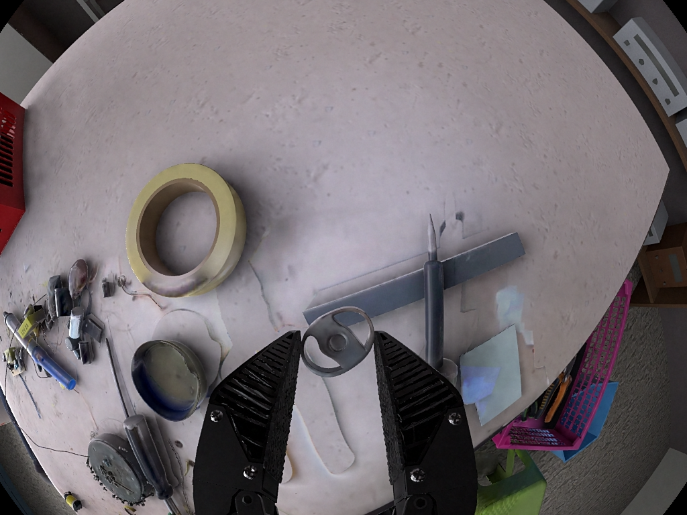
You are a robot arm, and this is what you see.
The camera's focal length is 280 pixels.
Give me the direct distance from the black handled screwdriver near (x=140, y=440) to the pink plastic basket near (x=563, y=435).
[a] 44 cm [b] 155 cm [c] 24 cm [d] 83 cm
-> d
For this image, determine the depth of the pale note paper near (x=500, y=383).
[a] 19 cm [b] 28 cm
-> a
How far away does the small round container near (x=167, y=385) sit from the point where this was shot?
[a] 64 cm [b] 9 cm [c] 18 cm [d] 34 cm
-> c
